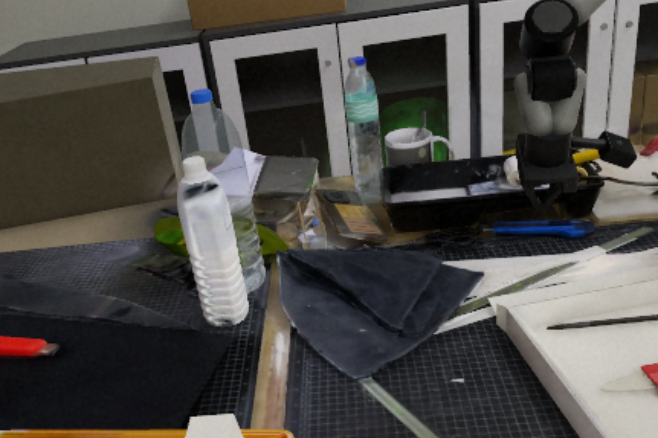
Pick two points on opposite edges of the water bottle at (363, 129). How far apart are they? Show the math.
Actual size ≈ 24.8 cm
Endpoints: (357, 56), (369, 202)
Apparent size = sqrt((369 - 357)^2 + (202 - 56)^2) = 146 px
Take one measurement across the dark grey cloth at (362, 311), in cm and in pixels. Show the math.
Actual size ≈ 21.8 cm
Endpoints: (287, 316), (459, 306)
Apparent size = sqrt((459 - 287)^2 + (316 - 306)^2) = 172 px
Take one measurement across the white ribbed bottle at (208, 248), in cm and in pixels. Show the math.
Actual size ≈ 6.0 cm
Endpoints: (189, 253), (236, 242)
Apparent size = sqrt((236 - 189)^2 + (253 - 242)^2) = 48 px
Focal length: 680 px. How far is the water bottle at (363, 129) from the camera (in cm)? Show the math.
Distance from the camera = focal length * actual size / apparent size = 680 * 24.8 / 146 = 115.5 cm
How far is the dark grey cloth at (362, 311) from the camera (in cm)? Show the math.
Distance from the camera = focal length * actual size / apparent size = 680 * 21.8 / 172 = 86.2 cm
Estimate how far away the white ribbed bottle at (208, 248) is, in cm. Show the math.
Distance from the camera = focal length * actual size / apparent size = 680 * 6.0 / 48 = 85.0 cm
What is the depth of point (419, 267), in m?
0.914
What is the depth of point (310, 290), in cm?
90.4
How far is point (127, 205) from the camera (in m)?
1.327
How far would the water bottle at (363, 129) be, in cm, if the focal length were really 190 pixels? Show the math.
Distance from the camera = focal length * actual size / apparent size = 190 * 24.8 / 146 = 32.3 cm
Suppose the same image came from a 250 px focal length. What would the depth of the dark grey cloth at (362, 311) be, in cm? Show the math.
Distance from the camera = focal length * actual size / apparent size = 250 * 21.8 / 172 = 31.7 cm
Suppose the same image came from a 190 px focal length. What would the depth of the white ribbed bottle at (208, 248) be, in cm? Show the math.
Distance from the camera = focal length * actual size / apparent size = 190 * 6.0 / 48 = 23.8 cm
